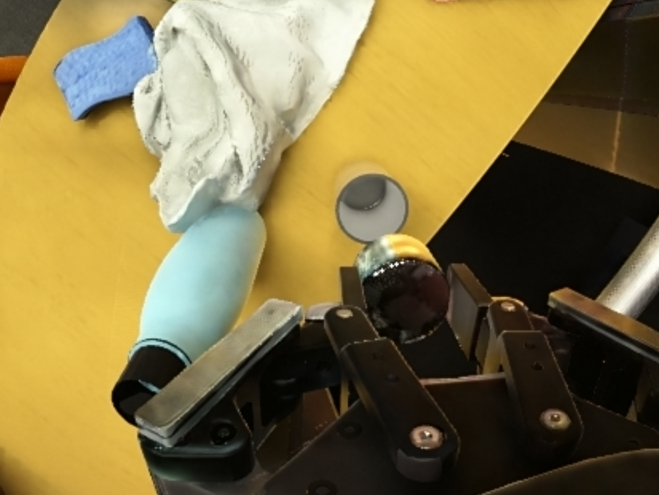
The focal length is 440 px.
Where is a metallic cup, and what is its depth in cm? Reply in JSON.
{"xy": [380, 206], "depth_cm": 41.4}
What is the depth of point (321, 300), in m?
0.452
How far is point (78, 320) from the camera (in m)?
0.448
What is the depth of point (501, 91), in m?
0.404
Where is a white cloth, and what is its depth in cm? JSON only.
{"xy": [254, 91], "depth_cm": 34.2}
